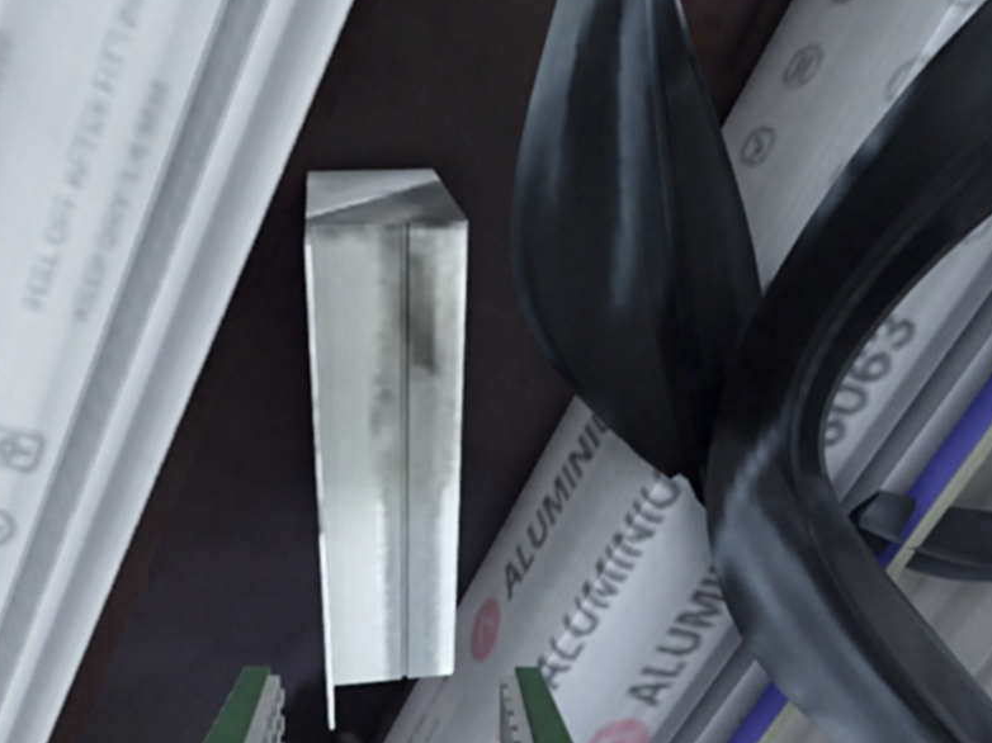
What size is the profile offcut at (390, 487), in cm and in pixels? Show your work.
Real span ≈ 12.0 cm
Opposite edges: (384, 170), (395, 679)
Span in the image = √((395 - 384)² + (679 - 170)²) = 509 px
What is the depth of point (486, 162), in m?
0.189
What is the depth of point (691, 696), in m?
0.193
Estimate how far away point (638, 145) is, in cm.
12.3
